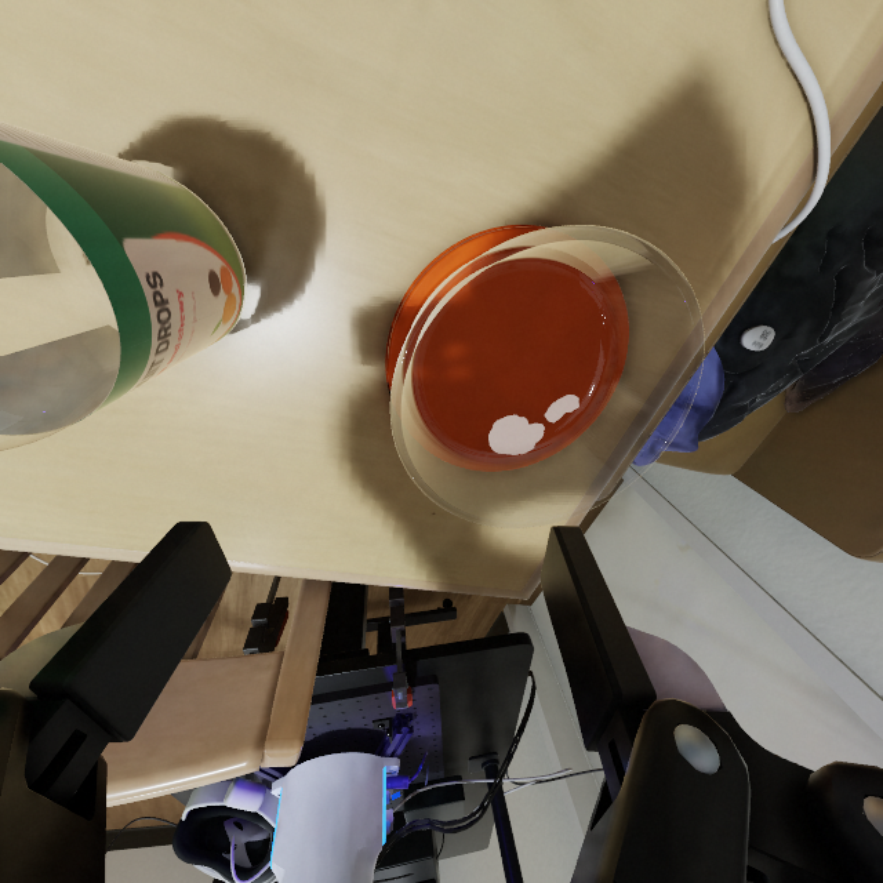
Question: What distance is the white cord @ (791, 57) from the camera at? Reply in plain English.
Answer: It's roughly 0.160 m from the lens.

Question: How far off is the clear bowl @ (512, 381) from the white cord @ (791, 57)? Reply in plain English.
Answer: Just about 0.196 m.

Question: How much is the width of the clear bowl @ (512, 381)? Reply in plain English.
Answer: Maybe 0.146 m.

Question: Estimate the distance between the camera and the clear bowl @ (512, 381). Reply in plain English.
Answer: Roughly 0.214 m.

